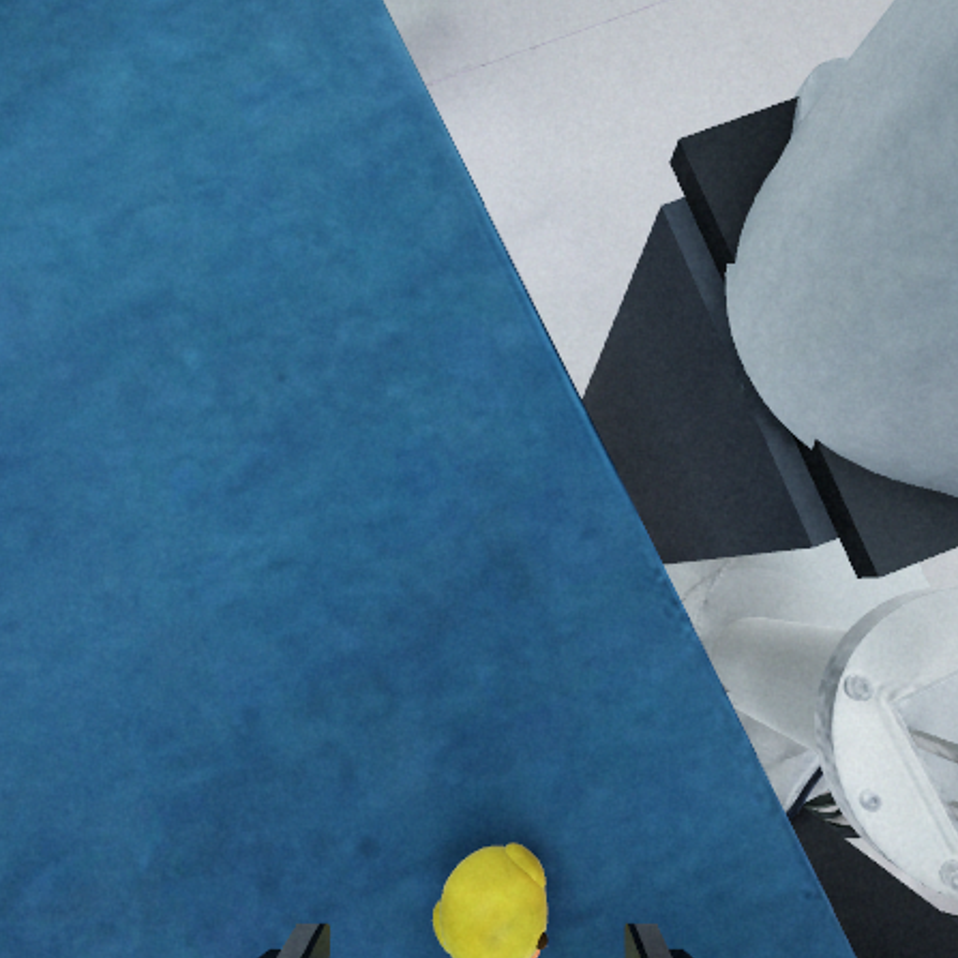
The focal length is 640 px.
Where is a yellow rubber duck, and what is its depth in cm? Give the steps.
Pixel: (479, 892)
Edges: (455, 868), (540, 952)
Span in pixels = sqrt((540 - 455)^2 + (952 - 868)^2) = 120 px
True span: about 3.4 cm
Distance from the camera = focal length * true span / span in pixels = 640 * 3.4 / 120 = 18.1 cm
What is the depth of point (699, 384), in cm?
26.9
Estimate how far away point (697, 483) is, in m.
0.316
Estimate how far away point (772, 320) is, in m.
0.207
